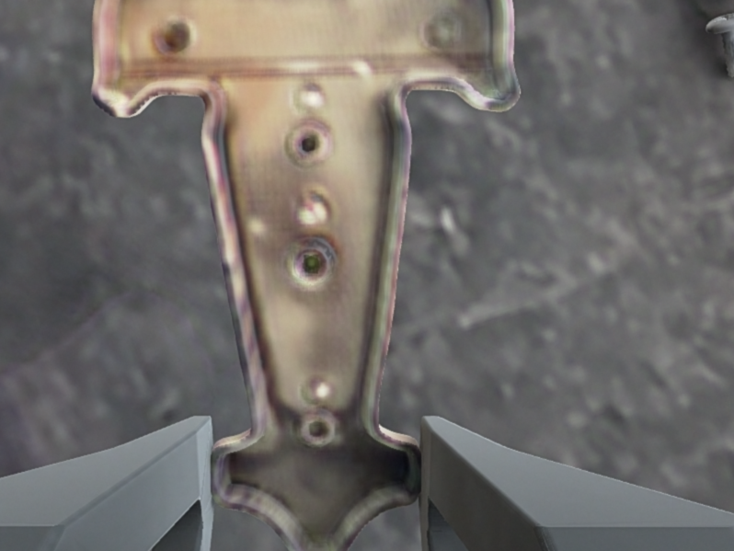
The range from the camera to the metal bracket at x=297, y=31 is 15.2 cm.
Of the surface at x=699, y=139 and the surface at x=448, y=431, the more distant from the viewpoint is the surface at x=699, y=139.
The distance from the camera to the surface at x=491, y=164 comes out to 22.2 cm.
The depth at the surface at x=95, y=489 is 9.7 cm.
